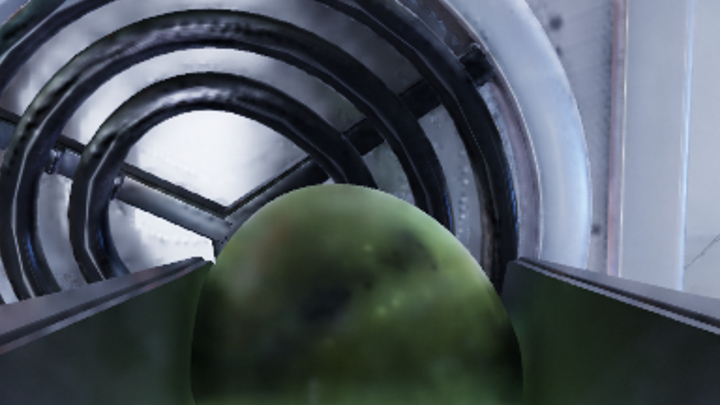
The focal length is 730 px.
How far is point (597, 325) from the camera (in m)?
0.061
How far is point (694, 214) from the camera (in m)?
0.214
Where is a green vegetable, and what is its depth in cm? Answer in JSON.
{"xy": [411, 359], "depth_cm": 6.9}
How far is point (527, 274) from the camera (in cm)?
8.2
